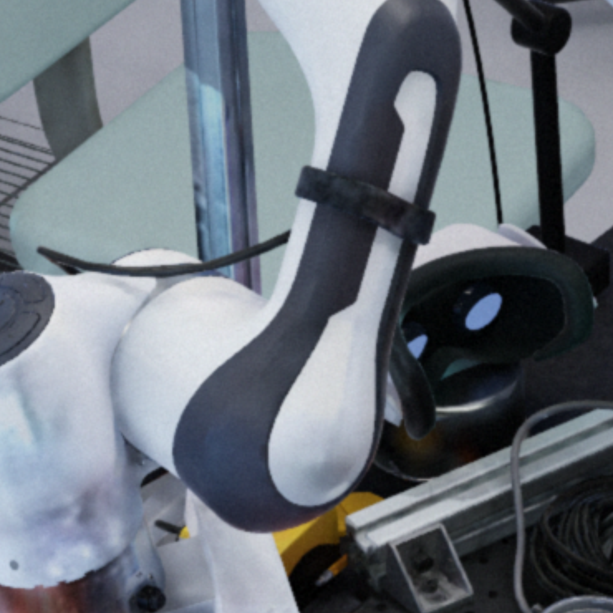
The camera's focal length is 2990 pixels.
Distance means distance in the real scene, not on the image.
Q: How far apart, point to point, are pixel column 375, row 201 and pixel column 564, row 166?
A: Around 155 centimeters.
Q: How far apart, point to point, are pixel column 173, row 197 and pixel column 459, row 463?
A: Around 91 centimeters.
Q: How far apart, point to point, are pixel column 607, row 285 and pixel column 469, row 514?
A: Around 35 centimeters.
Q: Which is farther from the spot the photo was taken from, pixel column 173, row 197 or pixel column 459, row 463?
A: Pixel column 173, row 197.
